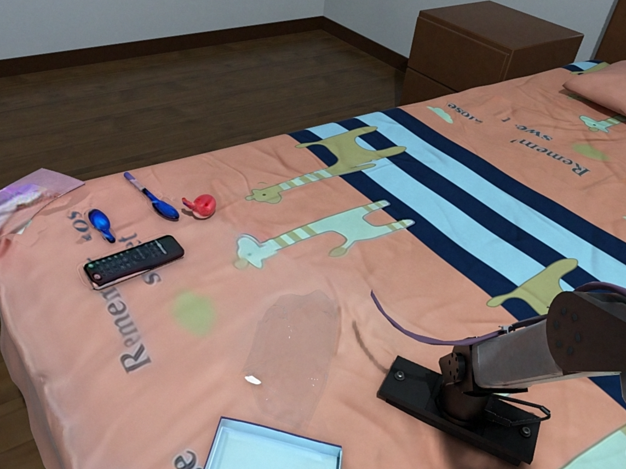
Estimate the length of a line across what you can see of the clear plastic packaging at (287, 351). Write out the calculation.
Real size: about 12.5 cm
Edges: (253, 340), (330, 367)
Size in pixels = sqrt((330 - 253)^2 + (367 - 340)^2) = 82 px
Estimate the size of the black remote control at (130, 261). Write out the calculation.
Real size: about 16.7 cm
Edges: (88, 277), (179, 243)
Size in pixels = sqrt((179 - 88)^2 + (277 - 243)^2) = 97 px
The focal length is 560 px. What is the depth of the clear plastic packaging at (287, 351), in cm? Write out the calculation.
Distance from the camera = focal length * real size / size in pixels = 560 * 12.5 / 82 = 85.4 cm
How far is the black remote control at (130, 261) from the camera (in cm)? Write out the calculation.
Distance from the camera = focal length * real size / size in pixels = 560 * 16.7 / 97 = 96.4 cm
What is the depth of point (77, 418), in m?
0.760
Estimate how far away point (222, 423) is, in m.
0.737
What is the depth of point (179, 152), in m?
2.198
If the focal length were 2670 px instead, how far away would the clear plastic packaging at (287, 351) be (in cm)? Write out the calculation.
Distance from the camera = focal length * real size / size in pixels = 2670 * 12.5 / 82 = 407.0 cm
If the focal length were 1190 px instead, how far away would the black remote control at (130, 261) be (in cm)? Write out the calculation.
Distance from the camera = focal length * real size / size in pixels = 1190 * 16.7 / 97 = 204.9 cm
